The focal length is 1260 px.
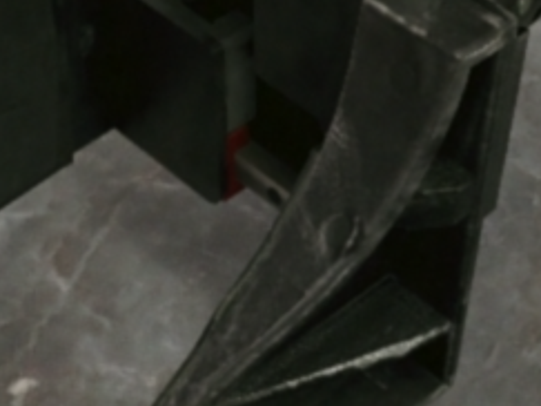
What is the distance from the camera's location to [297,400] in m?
0.265

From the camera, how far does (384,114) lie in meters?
0.212

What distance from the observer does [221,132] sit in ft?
0.964

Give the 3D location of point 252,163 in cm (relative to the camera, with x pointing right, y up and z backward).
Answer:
(-0.4, 0.9, -30.0)

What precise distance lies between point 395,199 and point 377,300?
0.050 meters

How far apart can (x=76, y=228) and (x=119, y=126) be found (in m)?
0.099

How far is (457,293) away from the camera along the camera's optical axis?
0.815 ft

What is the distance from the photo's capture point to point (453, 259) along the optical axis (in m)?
0.244

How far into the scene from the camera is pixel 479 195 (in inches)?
8.99

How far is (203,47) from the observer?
0.278 metres

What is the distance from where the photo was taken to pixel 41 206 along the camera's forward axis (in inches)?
16.73

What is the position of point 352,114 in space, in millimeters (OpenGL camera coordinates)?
(14, 15, -217)

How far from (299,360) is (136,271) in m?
0.170

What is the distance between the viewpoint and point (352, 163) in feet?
0.716

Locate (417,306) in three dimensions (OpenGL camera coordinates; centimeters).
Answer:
(3.0, -2.1, -25.8)
